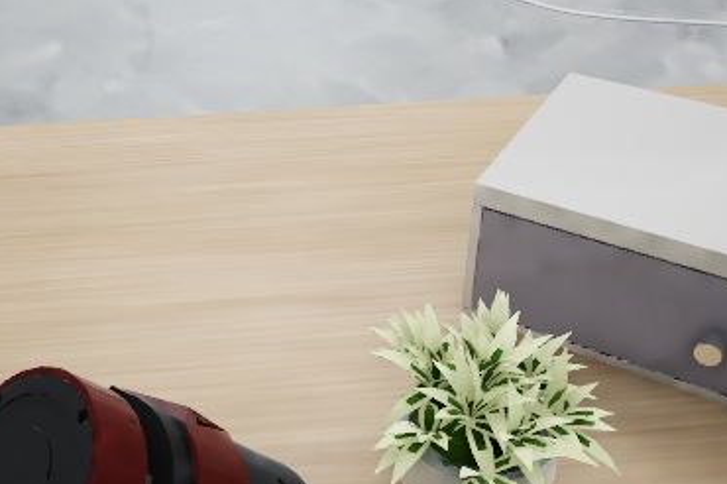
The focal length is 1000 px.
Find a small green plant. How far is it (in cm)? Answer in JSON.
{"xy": [480, 457], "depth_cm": 38.2}
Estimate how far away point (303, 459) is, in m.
0.451
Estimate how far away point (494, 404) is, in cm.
38.2
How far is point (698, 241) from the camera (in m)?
0.438
